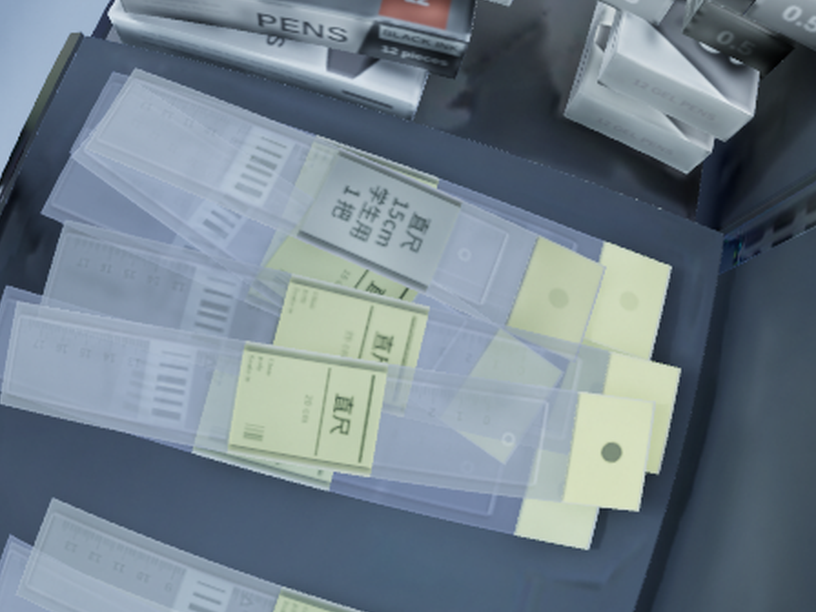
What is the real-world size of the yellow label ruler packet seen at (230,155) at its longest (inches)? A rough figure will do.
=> The real-world length of the yellow label ruler packet seen at (230,155) comes to approximately 8in.
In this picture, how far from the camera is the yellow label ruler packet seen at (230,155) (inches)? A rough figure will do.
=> The camera is separated from the yellow label ruler packet seen at (230,155) by 11in.
